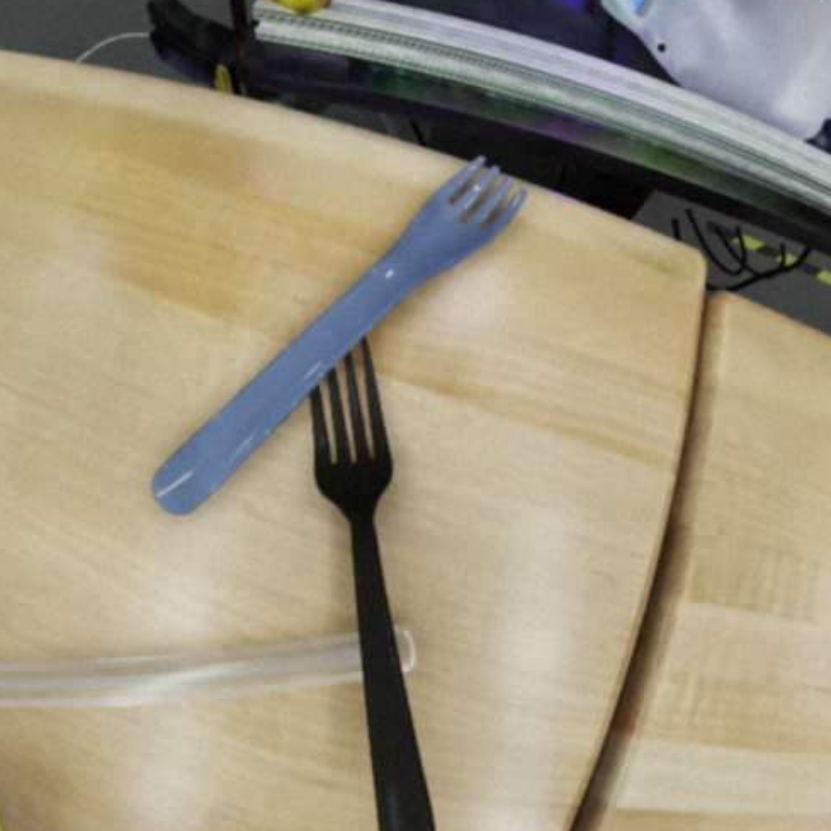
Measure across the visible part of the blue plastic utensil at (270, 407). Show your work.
Physical size: about 14.7 cm
Edges: (166, 512), (458, 220)
Size in the image = sqrt((458 - 166)^2 + (512 - 220)^2) = 413 px
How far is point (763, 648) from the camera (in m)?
0.191
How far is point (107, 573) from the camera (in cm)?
19.0
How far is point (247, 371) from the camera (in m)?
0.214
